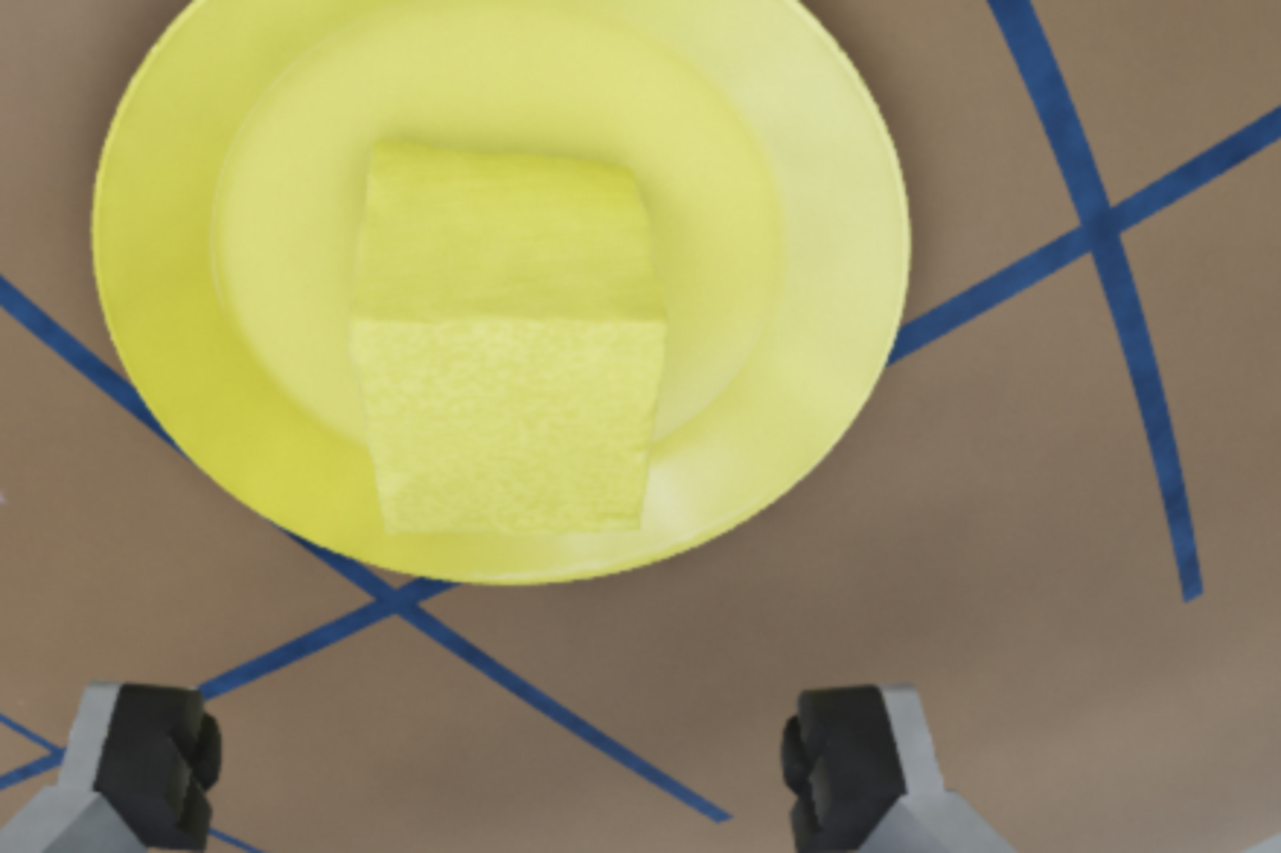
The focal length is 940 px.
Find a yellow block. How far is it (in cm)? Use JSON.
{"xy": [554, 356], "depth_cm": 15.8}
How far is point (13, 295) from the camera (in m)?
0.23
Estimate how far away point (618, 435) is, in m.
0.17
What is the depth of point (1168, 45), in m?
0.17
